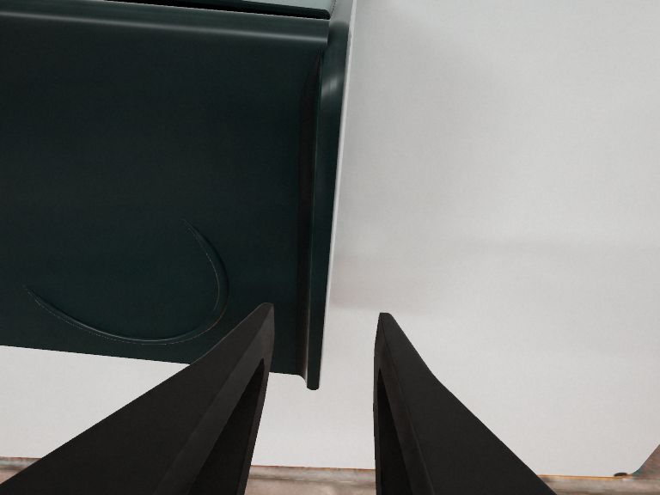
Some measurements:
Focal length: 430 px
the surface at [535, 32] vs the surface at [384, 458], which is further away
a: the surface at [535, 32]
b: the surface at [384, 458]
a
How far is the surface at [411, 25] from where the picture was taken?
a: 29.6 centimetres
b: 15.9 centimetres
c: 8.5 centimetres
b
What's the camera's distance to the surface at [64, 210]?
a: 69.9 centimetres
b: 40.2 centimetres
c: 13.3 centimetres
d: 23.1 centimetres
c
